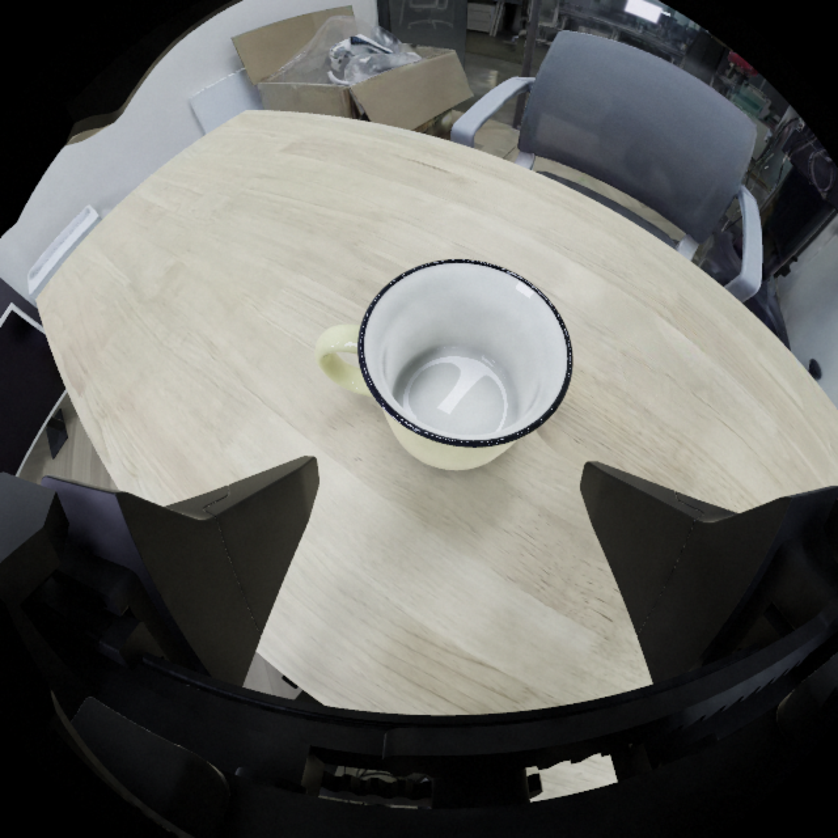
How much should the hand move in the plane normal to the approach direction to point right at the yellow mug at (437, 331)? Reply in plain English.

The sideways and vertical offset from the gripper's axis to the yellow mug at (437, 331) is 3 millimetres to the left and 34 millimetres up.

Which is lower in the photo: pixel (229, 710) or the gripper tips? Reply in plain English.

Pixel (229, 710) is lower in the photo.

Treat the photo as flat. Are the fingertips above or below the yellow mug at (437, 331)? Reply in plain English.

In the photo, the fingertips are below the yellow mug at (437, 331).

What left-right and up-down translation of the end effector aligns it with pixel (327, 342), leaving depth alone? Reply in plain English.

Depth aside, aligning with pixel (327, 342) needs a move of 58 millimetres to the left and 34 millimetres up.

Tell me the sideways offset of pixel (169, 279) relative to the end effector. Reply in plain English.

With respect to the gripper tips, the lateral displacement of pixel (169, 279) is 275 millimetres to the left.

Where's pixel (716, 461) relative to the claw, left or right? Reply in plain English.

Compared with the jaws, pixel (716, 461) is off to the right.

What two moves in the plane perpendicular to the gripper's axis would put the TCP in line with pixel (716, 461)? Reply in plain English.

In the gripper frame, pointing the fingers straight at pixel (716, 461) calls for a shift of 225 millimetres to the right and 48 millimetres down.

